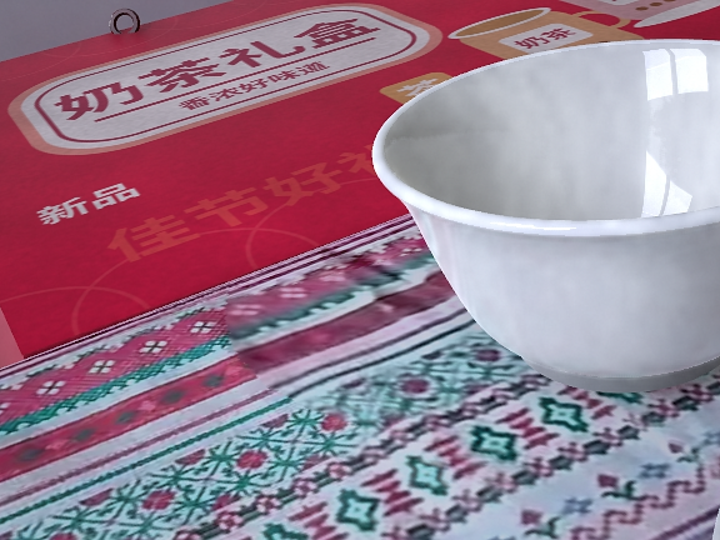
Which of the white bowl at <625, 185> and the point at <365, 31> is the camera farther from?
The point at <365, 31>
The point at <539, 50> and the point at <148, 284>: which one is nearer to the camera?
The point at <148, 284>
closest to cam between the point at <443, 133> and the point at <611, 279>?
The point at <611, 279>
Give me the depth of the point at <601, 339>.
22.8 centimeters
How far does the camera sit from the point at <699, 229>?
20.2 centimeters
